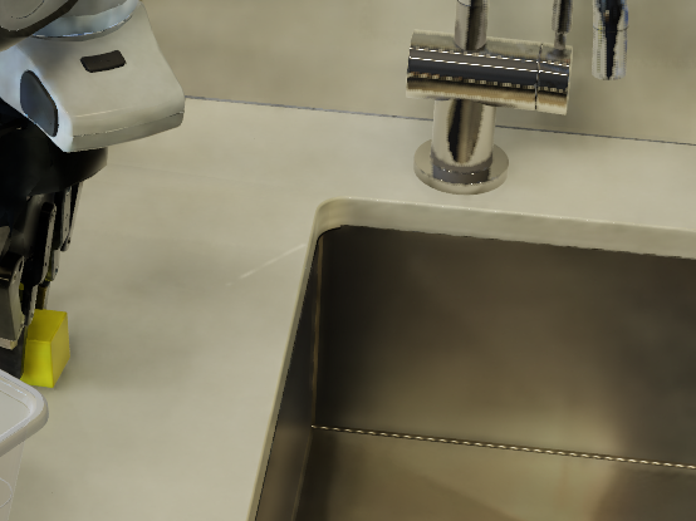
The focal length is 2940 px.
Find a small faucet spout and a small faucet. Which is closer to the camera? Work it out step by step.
Small faucet spout: pixel (609, 23), depth ≈ 147.3 cm
Small faucet: pixel (464, 143), depth ≈ 164.4 cm
Compare the depths: 147.3 < 164.4
Closer: small faucet spout
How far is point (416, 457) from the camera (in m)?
1.72
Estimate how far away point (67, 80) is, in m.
1.33
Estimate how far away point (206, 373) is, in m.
1.51
